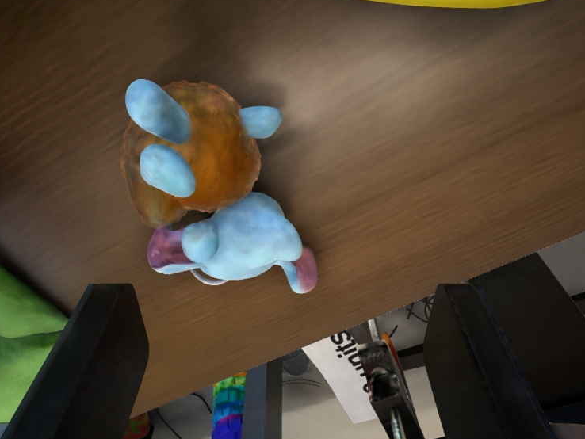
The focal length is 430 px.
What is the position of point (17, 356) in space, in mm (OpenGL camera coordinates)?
(-130, -65, -206)

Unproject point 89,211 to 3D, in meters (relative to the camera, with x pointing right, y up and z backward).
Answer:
(-0.085, 0.003, -0.184)

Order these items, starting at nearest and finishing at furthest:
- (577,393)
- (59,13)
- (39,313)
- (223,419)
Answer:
1. (59,13)
2. (39,313)
3. (577,393)
4. (223,419)

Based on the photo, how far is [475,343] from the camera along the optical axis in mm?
67

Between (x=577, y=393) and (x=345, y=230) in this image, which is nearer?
(x=345, y=230)

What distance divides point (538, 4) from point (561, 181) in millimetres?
74

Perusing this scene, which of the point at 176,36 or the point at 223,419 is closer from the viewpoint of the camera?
the point at 176,36

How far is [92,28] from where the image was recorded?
0.142m

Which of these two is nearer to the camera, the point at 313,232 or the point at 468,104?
the point at 468,104

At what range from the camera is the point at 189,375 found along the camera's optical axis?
252 mm

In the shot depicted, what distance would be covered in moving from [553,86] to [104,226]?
186mm

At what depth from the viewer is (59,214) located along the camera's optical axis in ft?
0.604

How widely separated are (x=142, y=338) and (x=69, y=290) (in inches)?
5.71

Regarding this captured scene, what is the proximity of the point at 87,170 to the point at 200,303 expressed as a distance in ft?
0.275

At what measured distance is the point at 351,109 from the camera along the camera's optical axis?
160 millimetres

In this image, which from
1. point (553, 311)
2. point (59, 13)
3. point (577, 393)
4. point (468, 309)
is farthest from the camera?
point (553, 311)

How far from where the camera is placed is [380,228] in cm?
19.2

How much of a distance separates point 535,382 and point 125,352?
1.230ft

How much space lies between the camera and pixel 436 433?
1.636 meters

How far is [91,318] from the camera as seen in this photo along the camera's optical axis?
0.238 ft

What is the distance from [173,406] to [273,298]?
4.783ft

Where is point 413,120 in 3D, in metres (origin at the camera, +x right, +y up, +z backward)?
(0.045, 0.037, -0.162)

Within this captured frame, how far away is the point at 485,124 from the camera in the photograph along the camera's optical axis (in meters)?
0.164
